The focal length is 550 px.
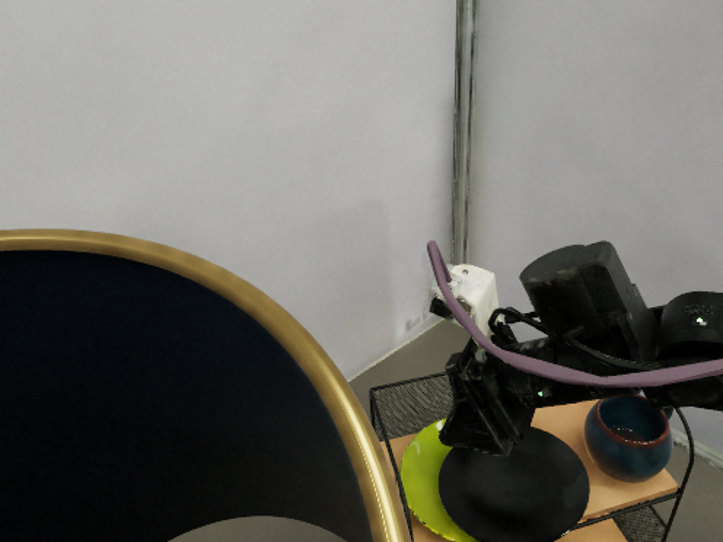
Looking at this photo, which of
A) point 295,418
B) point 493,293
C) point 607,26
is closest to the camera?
point 295,418

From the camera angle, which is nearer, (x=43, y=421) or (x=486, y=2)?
(x=43, y=421)

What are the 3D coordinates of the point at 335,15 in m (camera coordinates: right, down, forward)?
(-0.030, -0.334, 0.717)

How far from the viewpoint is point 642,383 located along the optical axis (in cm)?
31.8

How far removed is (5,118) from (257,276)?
1.116ft

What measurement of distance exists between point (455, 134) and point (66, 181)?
1.975ft

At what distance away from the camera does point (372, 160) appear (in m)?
0.852

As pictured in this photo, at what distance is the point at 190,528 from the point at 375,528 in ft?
0.994

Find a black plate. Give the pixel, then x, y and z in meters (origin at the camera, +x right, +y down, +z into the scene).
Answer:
(507, 506), at (0.143, 0.227, 0.519)

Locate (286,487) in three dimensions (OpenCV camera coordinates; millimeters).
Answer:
(-39, 117, 308)

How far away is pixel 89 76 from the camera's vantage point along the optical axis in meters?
0.572

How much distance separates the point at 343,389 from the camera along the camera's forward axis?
4.77 inches

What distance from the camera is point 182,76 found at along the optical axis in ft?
2.057

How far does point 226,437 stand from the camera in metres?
0.269

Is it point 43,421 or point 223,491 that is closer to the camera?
point 43,421

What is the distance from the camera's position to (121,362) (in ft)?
0.724

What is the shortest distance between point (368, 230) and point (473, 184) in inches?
9.89

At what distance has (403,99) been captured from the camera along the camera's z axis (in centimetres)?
84.6
